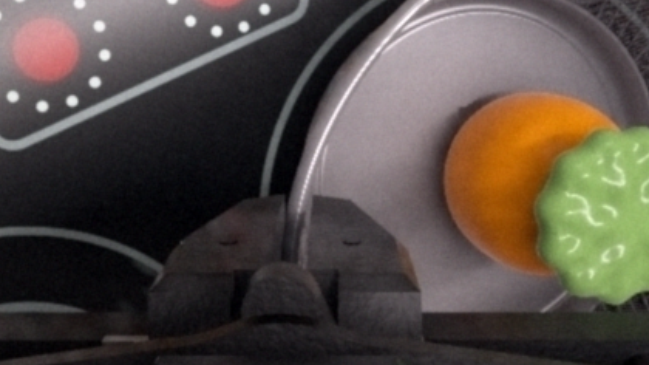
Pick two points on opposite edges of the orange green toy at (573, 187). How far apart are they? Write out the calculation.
Actual size ≈ 3.7 cm
Edge pixels: (540, 275), (602, 113)
Apparent size = √((602 - 540)² + (275 - 113)²) = 173 px
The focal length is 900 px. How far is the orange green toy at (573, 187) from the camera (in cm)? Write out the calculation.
Depth = focal length · actual size / apparent size = 900 · 3.7 / 173 = 19.2 cm
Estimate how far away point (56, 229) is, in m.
0.19
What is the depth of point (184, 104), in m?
0.20
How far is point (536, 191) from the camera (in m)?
0.18
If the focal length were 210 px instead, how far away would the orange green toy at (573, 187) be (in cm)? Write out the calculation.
Depth = focal length · actual size / apparent size = 210 · 3.7 / 173 = 4.5 cm
